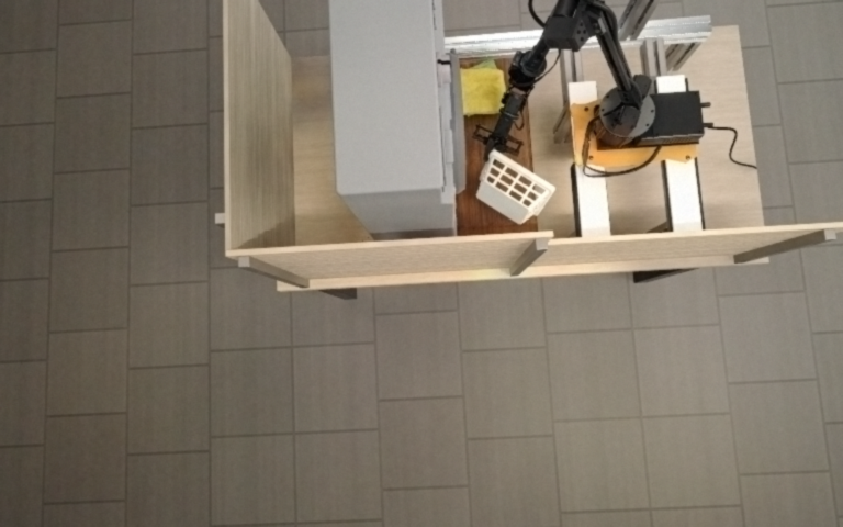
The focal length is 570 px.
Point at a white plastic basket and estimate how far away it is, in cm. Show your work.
Position in the image: (506, 200)
Edge pixels: (482, 171), (542, 208)
Span in the image = sqrt((542 - 482)**2 + (208 - 171)**2) = 70 px
Real span ~ 14.5 cm
Distance = focal length * real span / span in the image = 570 * 14.5 / 70 = 118.1 cm
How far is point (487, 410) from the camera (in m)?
2.015
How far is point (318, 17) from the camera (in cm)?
223.5
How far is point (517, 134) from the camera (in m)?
1.242
